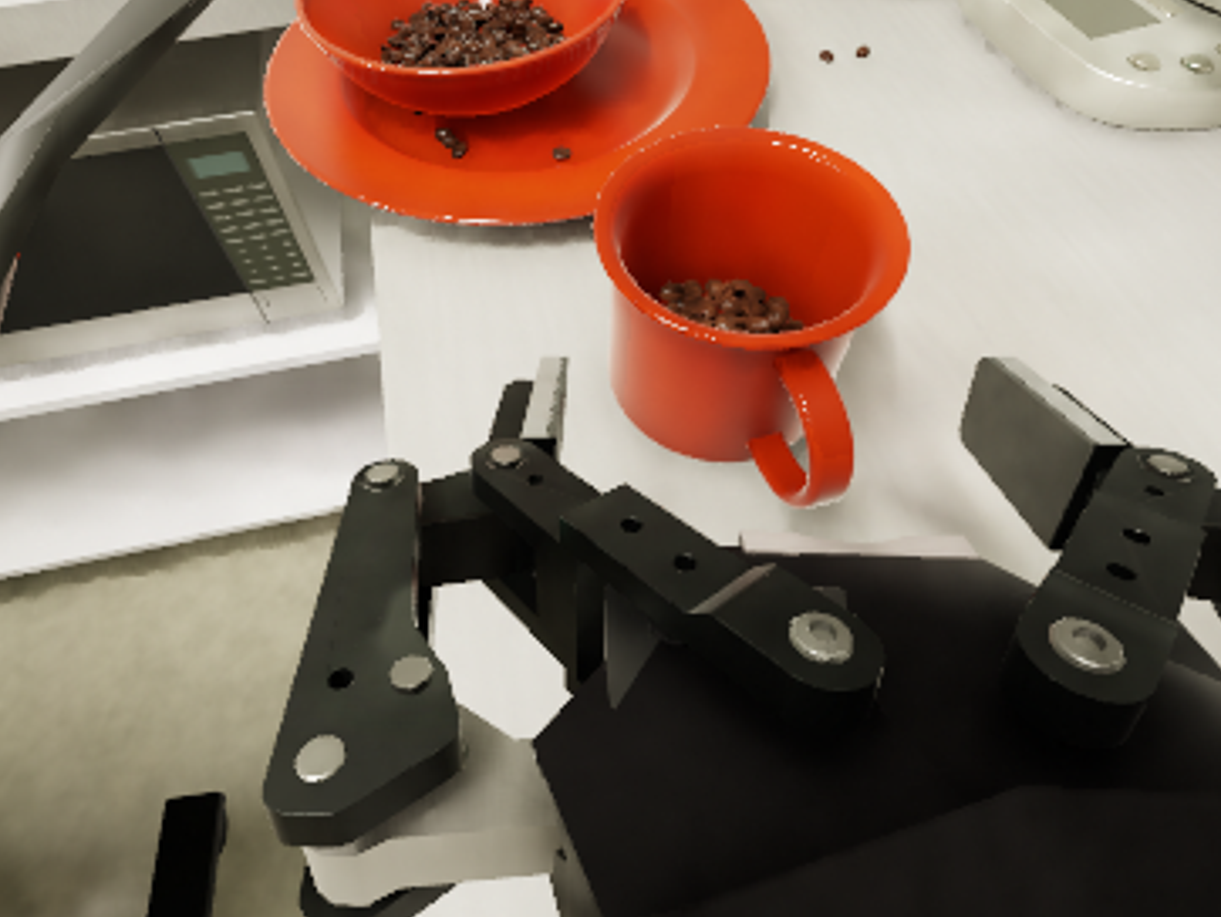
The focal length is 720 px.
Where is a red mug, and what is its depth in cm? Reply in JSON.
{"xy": [693, 359], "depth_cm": 20.7}
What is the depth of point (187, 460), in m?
1.175
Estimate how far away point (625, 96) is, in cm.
37.1
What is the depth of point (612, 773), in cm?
7.0
